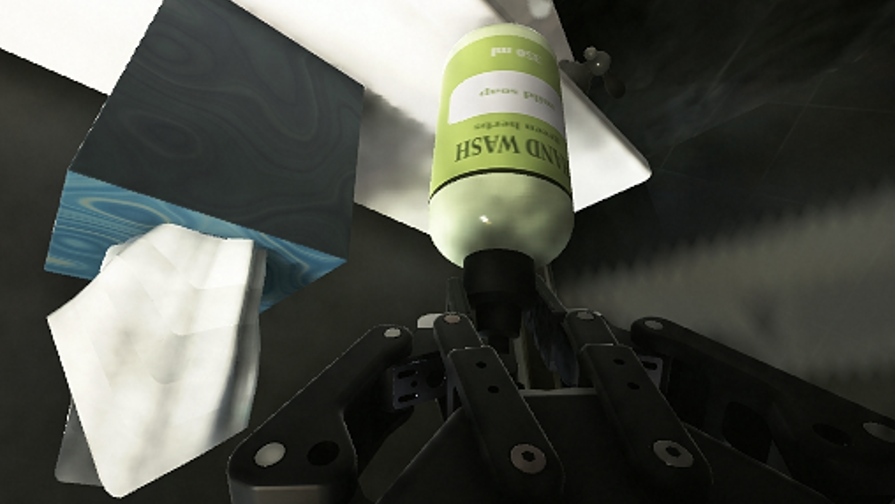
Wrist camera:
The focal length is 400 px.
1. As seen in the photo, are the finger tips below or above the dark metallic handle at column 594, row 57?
Below
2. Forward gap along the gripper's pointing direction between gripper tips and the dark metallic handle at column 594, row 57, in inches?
8.8 inches
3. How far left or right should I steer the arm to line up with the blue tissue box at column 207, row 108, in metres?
0.126 metres left
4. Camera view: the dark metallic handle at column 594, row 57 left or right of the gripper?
Right
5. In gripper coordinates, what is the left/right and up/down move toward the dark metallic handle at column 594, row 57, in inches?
5.0 inches right and 5.1 inches up
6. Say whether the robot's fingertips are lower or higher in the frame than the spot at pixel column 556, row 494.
Higher
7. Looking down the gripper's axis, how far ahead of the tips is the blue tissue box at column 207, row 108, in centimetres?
3.3 centimetres
